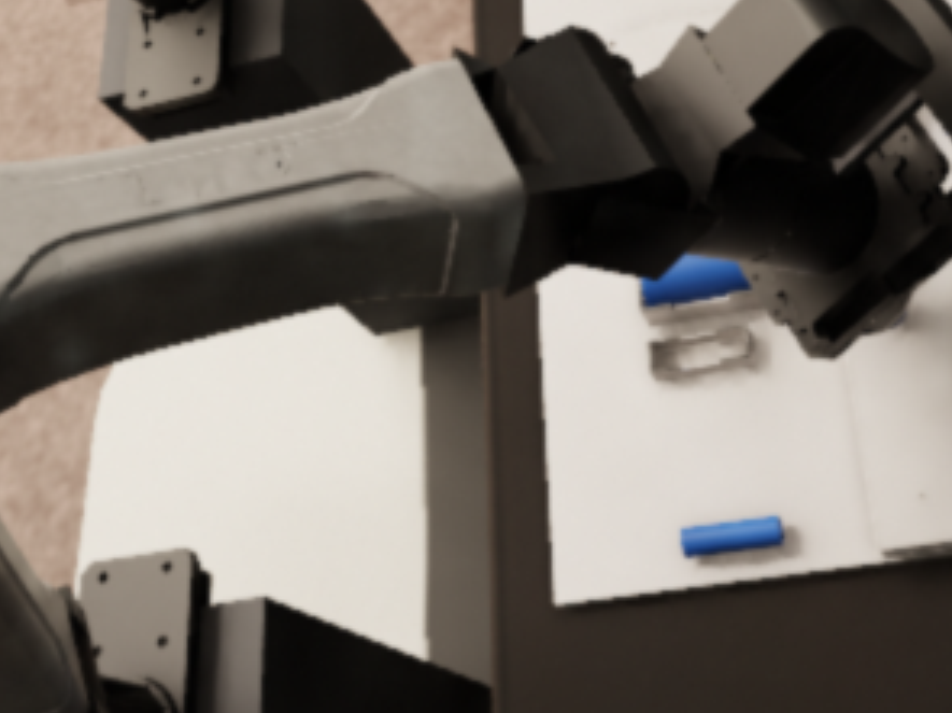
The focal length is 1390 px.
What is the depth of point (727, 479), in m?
0.712
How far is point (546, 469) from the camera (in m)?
0.749
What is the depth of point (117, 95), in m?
0.964
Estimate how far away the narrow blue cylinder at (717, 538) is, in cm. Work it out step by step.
Actual span ≈ 5.1 cm
Opposite edges: (681, 543), (784, 530)
Span in pixels = √((784 − 681)² + (543 − 530)²) = 104 px
Distance from the camera = focal length × actual span / span in pixels = 1390 × 5.1 / 104 = 68.2 cm
